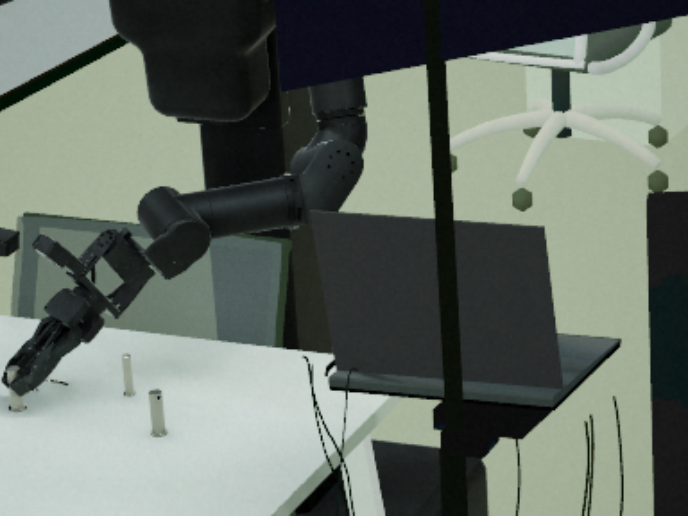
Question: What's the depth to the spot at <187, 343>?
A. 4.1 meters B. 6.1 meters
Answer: A

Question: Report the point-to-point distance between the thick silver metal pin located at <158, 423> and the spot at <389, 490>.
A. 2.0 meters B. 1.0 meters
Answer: B

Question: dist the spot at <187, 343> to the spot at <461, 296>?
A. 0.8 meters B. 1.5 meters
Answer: A

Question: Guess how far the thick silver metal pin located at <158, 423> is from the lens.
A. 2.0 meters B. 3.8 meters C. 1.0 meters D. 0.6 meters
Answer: B

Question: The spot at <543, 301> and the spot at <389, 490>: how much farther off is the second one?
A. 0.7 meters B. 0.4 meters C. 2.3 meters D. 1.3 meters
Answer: D

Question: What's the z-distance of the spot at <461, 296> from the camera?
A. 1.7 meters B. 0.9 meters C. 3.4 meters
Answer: C

